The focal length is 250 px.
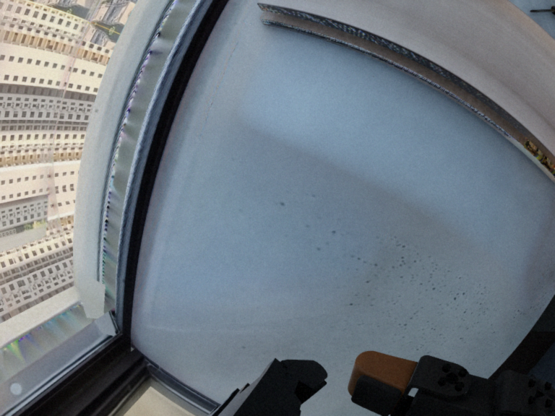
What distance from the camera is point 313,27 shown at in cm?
24.4

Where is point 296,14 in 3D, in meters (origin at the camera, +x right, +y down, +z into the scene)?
(0.022, -0.224, 0.224)

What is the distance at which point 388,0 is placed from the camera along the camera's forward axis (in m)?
0.186

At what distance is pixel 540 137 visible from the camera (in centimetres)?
16.6

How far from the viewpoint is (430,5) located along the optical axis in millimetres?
173

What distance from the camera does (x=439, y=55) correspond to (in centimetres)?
18.8

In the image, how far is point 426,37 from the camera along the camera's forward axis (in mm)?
187

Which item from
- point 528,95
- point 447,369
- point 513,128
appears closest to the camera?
point 447,369

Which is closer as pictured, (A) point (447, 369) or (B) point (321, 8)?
(A) point (447, 369)

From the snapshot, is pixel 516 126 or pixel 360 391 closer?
pixel 360 391

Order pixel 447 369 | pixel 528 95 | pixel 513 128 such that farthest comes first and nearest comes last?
1. pixel 513 128
2. pixel 528 95
3. pixel 447 369

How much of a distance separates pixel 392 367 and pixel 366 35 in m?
0.290

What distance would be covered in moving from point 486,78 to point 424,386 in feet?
0.967

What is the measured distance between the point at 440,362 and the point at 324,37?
1.083ft

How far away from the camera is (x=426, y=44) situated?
0.620 ft

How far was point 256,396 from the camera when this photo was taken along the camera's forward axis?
6.1 centimetres

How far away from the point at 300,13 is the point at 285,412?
12.88 inches

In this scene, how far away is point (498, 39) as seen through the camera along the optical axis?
0.156 metres

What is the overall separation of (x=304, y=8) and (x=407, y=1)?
12.0 cm

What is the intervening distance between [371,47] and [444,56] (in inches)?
3.44

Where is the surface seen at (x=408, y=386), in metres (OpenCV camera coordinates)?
(0.053, 0.072, 0.072)

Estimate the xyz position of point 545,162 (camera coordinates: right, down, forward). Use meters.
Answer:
(0.352, -0.059, 0.183)
